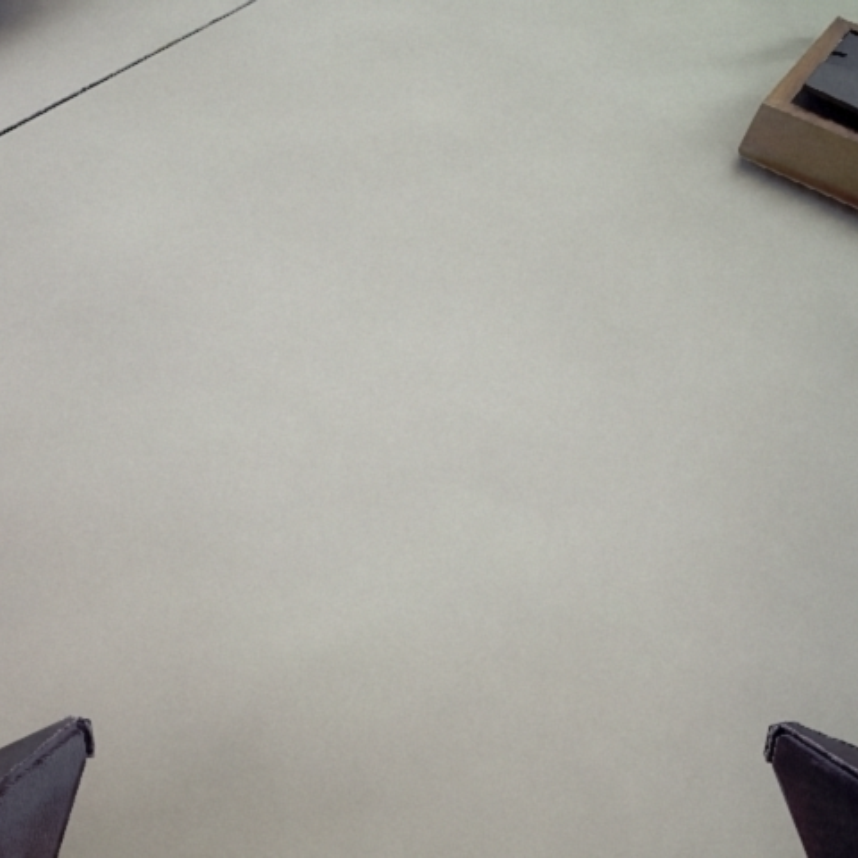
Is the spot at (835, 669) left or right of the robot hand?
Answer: Right
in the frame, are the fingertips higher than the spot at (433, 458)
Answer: No
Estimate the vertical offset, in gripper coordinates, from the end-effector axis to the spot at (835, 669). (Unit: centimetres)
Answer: 5.3 cm down
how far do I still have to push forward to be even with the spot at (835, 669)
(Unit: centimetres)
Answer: 8.2 cm
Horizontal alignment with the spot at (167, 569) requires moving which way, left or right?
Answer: Left
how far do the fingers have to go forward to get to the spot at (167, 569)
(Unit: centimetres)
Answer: 8.7 cm
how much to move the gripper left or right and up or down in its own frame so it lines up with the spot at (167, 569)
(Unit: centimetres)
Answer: 6.2 cm left / 2.7 cm down
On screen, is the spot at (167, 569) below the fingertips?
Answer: No
